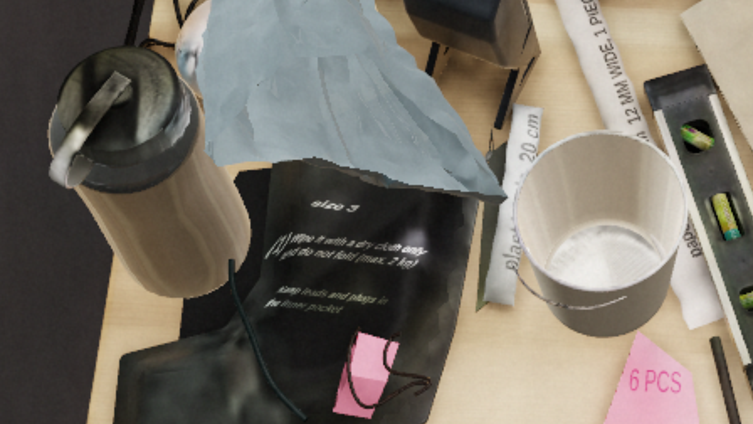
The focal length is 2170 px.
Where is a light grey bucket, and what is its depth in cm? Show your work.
Position in the image: (619, 281)
Edges: (512, 207), (677, 254)
Apparent size = √((677 − 512)² + (254 − 207)²) = 172 px
True size ≈ 9.8 cm
Depth = focal length × true size / apparent size = 2170 × 9.8 / 172 = 123.6 cm
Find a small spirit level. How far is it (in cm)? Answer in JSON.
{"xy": [684, 100], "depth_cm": 137.5}
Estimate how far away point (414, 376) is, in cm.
124.3
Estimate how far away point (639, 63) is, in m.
1.40
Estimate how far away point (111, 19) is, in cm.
252.3
